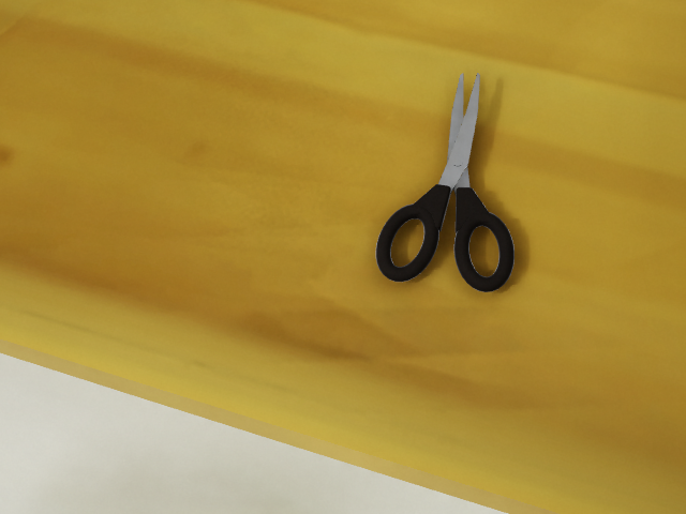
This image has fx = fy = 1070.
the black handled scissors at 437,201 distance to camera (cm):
53
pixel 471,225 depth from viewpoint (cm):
52
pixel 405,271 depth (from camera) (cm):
51
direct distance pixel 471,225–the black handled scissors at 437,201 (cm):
2
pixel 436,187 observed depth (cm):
53
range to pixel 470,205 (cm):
53
